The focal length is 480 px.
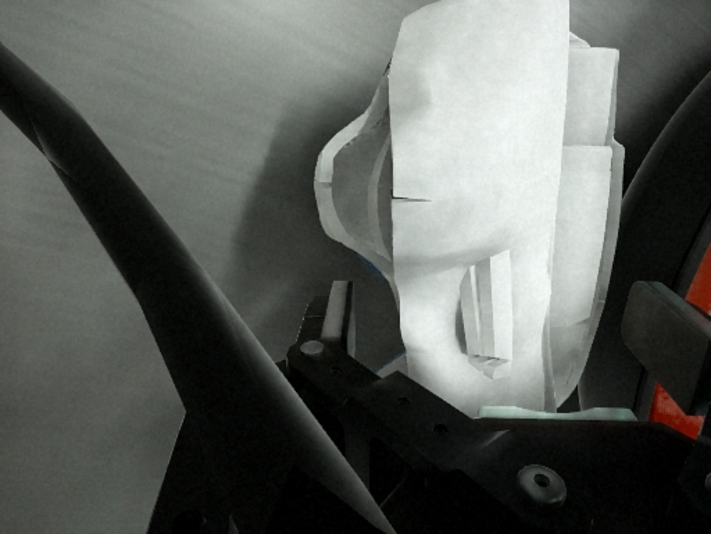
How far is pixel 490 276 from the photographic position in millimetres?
111

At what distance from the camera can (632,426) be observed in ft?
0.293

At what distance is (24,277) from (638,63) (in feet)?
0.737

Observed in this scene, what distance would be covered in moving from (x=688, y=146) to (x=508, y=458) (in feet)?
0.497

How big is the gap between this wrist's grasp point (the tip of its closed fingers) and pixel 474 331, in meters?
0.052

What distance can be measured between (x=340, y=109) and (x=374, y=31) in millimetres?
25

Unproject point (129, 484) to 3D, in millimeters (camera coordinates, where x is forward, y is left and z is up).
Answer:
(166, 77, -75)

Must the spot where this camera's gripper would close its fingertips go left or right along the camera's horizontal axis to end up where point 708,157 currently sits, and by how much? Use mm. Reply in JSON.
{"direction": "right", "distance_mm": 71}

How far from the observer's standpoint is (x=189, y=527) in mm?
74

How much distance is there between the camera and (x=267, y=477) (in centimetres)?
1.7

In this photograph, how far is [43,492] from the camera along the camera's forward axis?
0.508ft

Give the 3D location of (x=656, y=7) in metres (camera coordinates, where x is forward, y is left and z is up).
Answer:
(0.183, -0.114, 0.098)

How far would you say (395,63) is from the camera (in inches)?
3.84

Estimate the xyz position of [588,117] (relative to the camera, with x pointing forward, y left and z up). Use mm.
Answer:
(133, -64, 41)

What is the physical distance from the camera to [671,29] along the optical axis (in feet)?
0.621

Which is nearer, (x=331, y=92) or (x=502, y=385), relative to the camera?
(x=502, y=385)

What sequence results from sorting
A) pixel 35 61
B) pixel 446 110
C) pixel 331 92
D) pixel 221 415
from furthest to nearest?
pixel 331 92
pixel 35 61
pixel 446 110
pixel 221 415

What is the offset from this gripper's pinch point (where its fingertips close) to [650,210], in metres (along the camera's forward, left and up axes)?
(0.007, -0.063, 0.028)

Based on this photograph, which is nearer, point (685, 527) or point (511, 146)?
point (685, 527)

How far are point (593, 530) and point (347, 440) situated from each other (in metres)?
0.044

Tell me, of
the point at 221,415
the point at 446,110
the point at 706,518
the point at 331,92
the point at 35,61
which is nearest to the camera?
the point at 221,415

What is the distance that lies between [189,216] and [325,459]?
136 millimetres

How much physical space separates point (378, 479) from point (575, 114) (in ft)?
0.351

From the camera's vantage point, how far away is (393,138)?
0.091 metres

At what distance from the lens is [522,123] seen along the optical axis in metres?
0.092

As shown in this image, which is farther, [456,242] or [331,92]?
[331,92]

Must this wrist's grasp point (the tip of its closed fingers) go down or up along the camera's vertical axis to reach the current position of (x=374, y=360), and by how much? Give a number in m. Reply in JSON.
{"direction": "down", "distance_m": 0.029}
